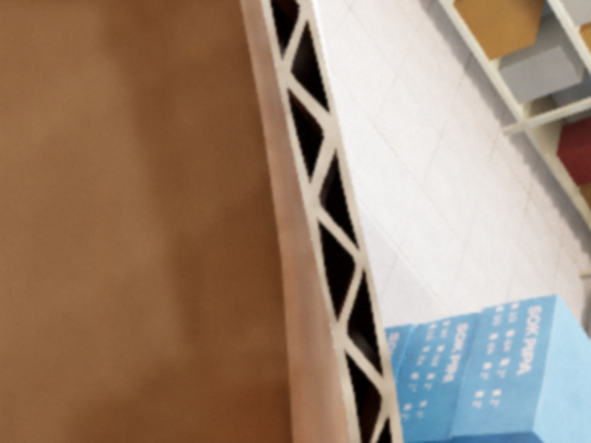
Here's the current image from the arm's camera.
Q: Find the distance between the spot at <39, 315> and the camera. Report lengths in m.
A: 0.377 meters
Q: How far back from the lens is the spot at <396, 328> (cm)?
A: 170.0 centimeters
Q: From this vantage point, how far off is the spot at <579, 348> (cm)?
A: 146.1 centimeters
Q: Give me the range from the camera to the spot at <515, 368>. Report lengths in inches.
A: 55.1 inches
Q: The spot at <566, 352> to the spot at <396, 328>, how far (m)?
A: 0.391 meters
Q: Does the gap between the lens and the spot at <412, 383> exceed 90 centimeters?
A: yes
